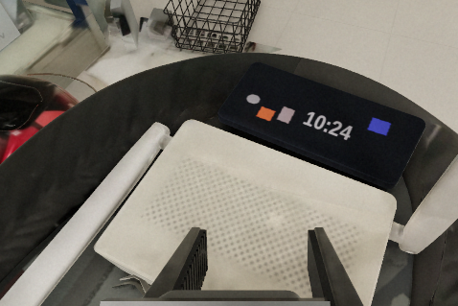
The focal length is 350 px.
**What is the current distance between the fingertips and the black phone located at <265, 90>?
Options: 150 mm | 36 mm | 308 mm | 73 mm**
150 mm

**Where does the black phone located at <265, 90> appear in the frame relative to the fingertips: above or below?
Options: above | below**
above

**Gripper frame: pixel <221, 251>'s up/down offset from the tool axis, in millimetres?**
15 mm down

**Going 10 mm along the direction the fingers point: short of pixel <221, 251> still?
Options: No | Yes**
Yes

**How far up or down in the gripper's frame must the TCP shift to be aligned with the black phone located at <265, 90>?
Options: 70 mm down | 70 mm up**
70 mm up

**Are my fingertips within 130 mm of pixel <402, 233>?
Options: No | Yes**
Yes

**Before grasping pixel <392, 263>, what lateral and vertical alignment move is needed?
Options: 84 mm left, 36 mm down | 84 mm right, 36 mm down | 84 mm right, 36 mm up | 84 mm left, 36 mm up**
84 mm right, 36 mm down

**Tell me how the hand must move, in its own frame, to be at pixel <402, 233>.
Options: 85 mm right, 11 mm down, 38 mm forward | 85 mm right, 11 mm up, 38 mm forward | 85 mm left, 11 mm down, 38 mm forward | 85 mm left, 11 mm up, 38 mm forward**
85 mm right, 11 mm down, 38 mm forward

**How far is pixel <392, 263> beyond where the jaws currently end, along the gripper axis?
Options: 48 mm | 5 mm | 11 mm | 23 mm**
48 mm

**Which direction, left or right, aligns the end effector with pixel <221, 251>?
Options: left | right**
left

